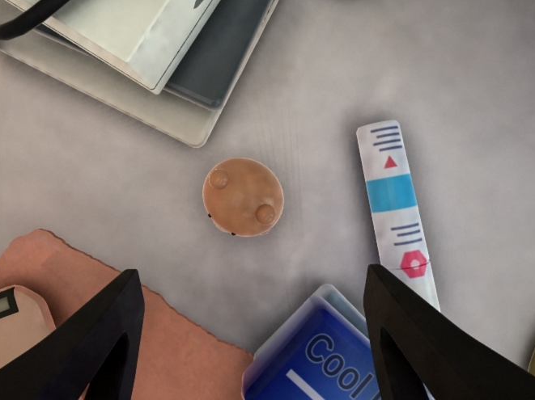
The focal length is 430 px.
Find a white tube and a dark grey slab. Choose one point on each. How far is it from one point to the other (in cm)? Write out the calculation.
White tube: pixel (387, 145), depth ≈ 14.7 cm
Dark grey slab: pixel (247, 14), depth ≈ 15.2 cm
Gap in the image plane ≈ 6.7 cm
Depth gap = 15.2 - 14.7 = 0.5 cm
Straight-line distance = √(gap in the image plane² + depth gap²) = √(6.7² + 0.5²) = 6.7 cm
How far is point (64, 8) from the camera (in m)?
0.115
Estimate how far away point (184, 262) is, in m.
0.163
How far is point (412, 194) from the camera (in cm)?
14.8
